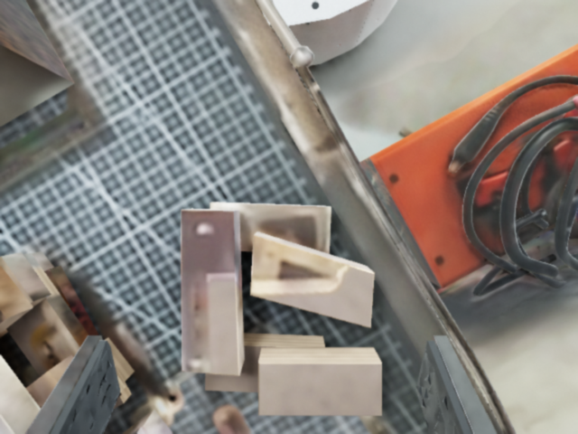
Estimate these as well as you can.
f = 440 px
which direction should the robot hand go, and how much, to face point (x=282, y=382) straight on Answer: Right: 0.004 m, down: 0.031 m
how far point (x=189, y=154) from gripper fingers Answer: 0.107 m
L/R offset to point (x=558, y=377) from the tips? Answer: Right: 0.273 m
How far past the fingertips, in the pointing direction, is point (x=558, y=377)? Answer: 0.210 m
